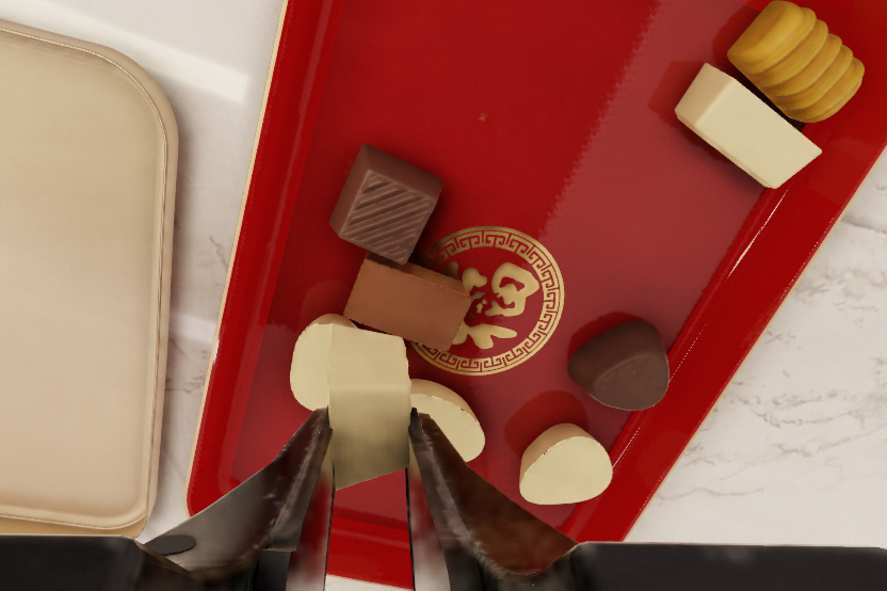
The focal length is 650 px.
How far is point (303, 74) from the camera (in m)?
0.181
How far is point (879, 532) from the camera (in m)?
0.291
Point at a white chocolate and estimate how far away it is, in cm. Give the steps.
Location: (565, 466)
Opposite edges: (521, 464), (610, 464)
Span in pixels = 610 − 521 = 89 px
Real span ≈ 3.2 cm
Distance from the camera = focal length × real span ÷ span in pixels = 650 × 3.2 ÷ 89 = 23.4 cm
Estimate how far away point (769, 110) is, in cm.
17.3
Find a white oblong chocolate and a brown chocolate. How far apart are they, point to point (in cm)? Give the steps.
White oblong chocolate: pixel (714, 101), depth ≈ 17.3 cm
Brown chocolate: pixel (410, 315), depth ≈ 20.6 cm
Offset across the image ≈ 9.7 cm
Depth offset = 20.6 − 17.3 = 3.3 cm
Distance = √(offset across the image² + depth offset²) = √(9.7² + 3.3²) = 10.2 cm
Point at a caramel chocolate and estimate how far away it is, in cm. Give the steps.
Location: (793, 63)
Opposite edges: (754, 20), (843, 105)
Span in pixels = √((843 − 754)² + (105 − 20)²) = 123 px
Real span ≈ 3.3 cm
Distance from the camera = focal length × real span ÷ span in pixels = 650 × 3.3 ÷ 123 = 17.4 cm
